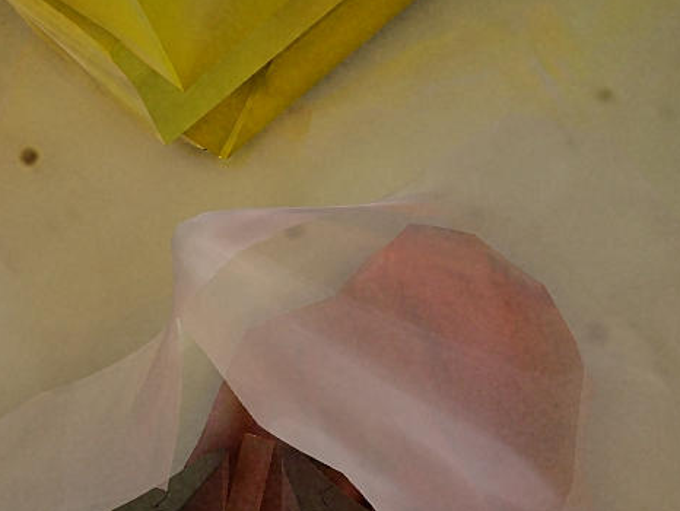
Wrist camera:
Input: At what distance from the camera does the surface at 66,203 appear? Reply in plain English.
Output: Roughly 16.8 cm from the viewpoint.
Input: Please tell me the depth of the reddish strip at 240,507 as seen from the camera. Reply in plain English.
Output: Estimated at 16.2 cm.
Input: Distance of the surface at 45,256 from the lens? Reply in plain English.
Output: About 16.7 cm from the camera.
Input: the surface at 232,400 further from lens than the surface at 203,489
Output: Yes
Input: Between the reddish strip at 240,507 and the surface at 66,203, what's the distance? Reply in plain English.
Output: About 11.6 cm apart.
